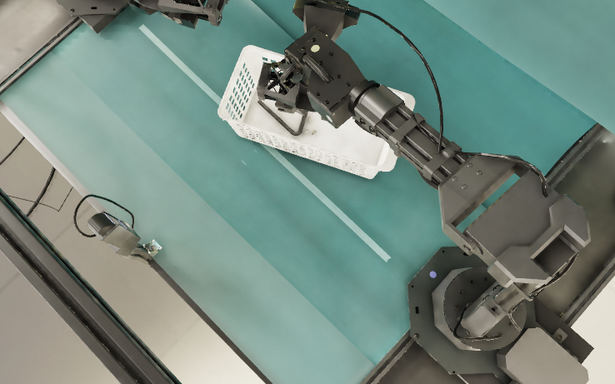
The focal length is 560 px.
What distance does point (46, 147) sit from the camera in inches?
41.40

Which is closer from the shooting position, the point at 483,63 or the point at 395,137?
the point at 395,137

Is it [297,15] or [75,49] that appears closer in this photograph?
[297,15]

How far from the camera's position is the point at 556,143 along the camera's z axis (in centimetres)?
102.3

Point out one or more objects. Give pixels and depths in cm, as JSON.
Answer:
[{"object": "white basket", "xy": [375, 154], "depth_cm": 102.1}, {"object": "hex key", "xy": [300, 131], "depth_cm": 102.6}]

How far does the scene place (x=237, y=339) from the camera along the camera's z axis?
0.96m

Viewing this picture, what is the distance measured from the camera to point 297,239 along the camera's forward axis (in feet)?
3.26

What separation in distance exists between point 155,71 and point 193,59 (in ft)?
0.25

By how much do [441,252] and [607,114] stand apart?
1.199 feet

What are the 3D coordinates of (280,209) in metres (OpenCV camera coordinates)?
(-0.048, 0.031, 1.006)

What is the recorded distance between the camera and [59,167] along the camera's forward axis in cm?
104.2

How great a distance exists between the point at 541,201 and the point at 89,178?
2.611 ft

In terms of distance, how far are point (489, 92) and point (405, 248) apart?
13.32 inches

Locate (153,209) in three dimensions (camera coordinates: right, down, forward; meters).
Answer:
(-0.276, 0.031, 1.012)

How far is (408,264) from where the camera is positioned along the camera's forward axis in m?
0.98

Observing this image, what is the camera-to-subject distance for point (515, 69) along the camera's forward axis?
3.475 ft

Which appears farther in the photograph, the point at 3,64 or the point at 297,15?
the point at 3,64

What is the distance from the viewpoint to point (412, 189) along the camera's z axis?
3.308ft
